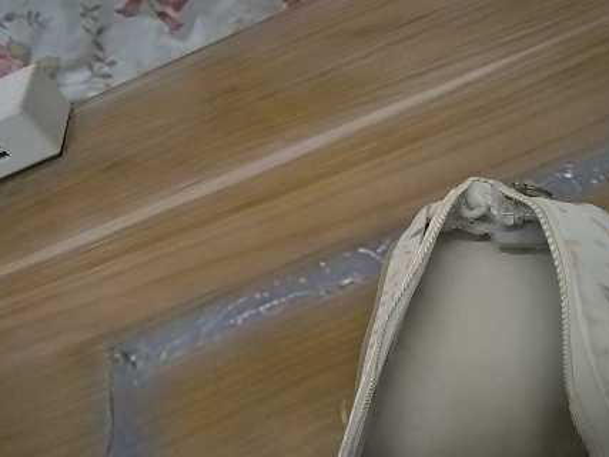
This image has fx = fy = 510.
The camera is separated from the spot at (420,344) by 190 mm.
The distance from the camera to the spot at (188,50) comes out to 442 mm.
The depth of the white socket box at (26,139) is 380 mm.
In this image, the depth of the spot at (32,147) is roughly 386 mm.
Measured from the camera, the spot at (64,209) is 355 mm away.
Comparing the spot at (475,329) and the spot at (40,169), the smaller distance from the camera belongs to the spot at (475,329).
